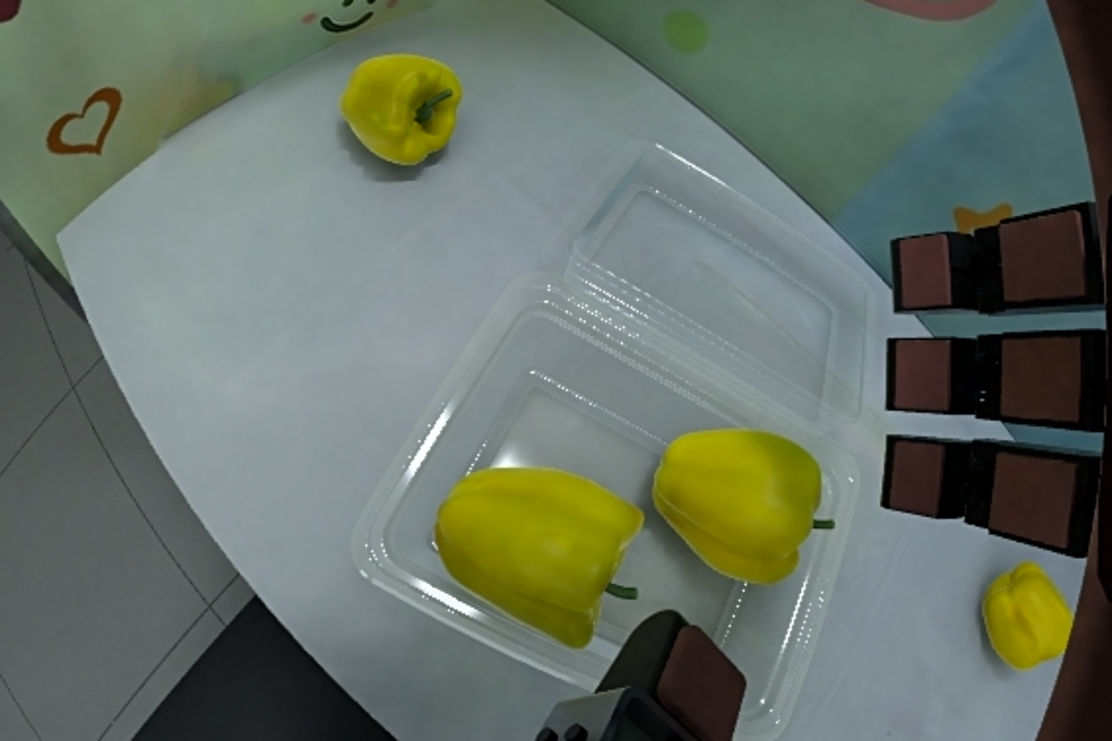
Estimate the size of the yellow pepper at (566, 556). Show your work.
True size ≈ 9.6 cm
Opposite edges: (452, 489), (636, 597)
Size in the image = √((636 - 452)² + (597 - 489)²) = 213 px
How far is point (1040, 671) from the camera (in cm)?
36.1
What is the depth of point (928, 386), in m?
0.162
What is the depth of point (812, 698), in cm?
29.1
